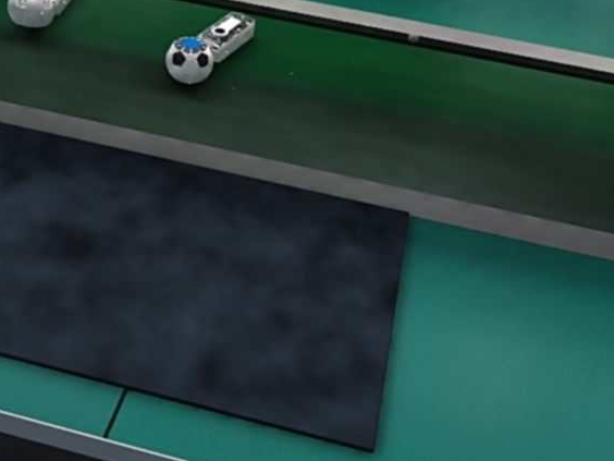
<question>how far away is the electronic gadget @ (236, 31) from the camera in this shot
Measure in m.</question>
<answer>1.035m</answer>
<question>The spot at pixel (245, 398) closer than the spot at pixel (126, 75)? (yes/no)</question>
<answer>yes</answer>
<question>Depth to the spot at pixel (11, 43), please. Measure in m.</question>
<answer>1.015m</answer>
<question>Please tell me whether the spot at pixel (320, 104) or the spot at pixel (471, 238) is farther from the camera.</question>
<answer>the spot at pixel (320, 104)</answer>
